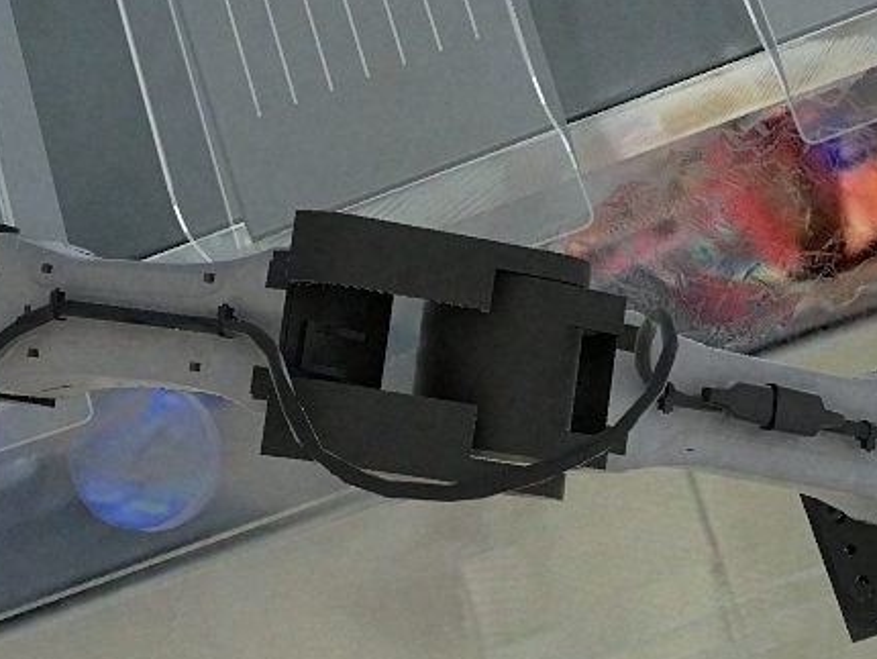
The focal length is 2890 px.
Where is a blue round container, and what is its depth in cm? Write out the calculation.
Location: (160, 476)
Edges: (69, 460), (222, 460)
Apparent span = 222 - 69 = 153 px
Actual span ≈ 10.4 cm
Depth = focal length · actual span / apparent span = 2890 · 10.4 / 153 = 196.4 cm
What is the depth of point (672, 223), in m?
1.914
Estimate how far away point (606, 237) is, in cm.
193.0
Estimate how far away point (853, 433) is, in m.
1.163
